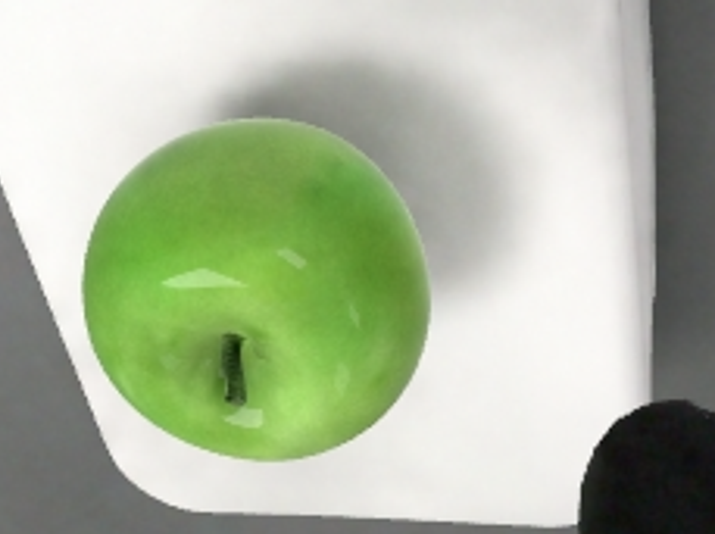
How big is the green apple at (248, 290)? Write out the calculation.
Real span ≈ 7.7 cm
Edge pixels: (81, 290), (430, 290)
Span in pixels = 430 − 81 = 349 px
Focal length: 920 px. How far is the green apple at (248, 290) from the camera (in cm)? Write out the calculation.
Depth = focal length × real span ÷ span in pixels = 920 × 7.7 ÷ 349 = 20.3 cm
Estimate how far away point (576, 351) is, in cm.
25.5
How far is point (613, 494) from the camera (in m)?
0.102
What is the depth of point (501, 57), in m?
0.222
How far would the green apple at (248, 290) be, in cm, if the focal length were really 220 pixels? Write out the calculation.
Depth = focal length × real span ÷ span in pixels = 220 × 7.7 ÷ 349 = 4.9 cm
